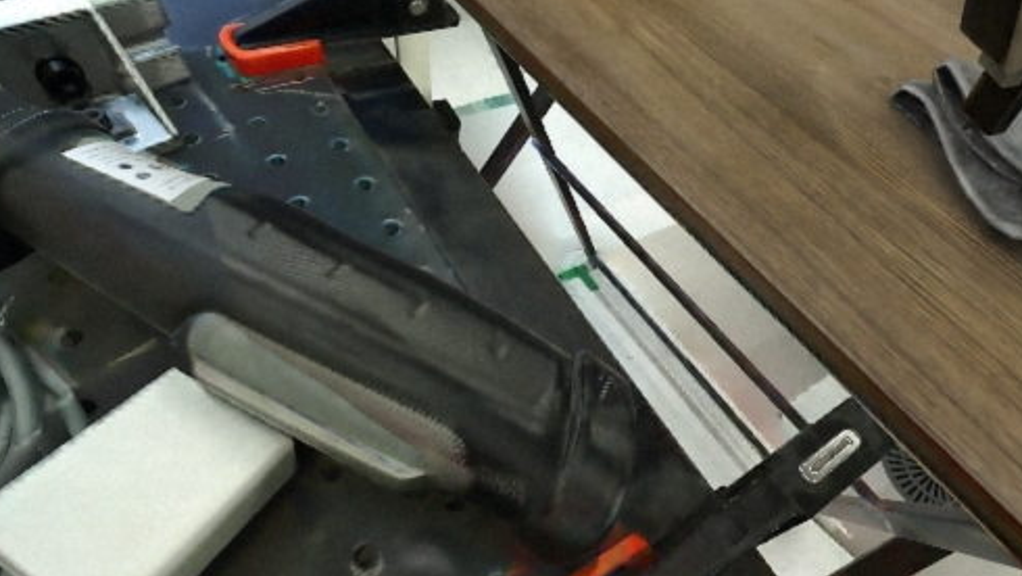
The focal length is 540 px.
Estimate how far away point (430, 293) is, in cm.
13.8
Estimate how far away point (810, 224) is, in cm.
26.5
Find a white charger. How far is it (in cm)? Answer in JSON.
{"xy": [134, 552], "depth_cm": 10.6}
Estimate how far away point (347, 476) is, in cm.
15.0
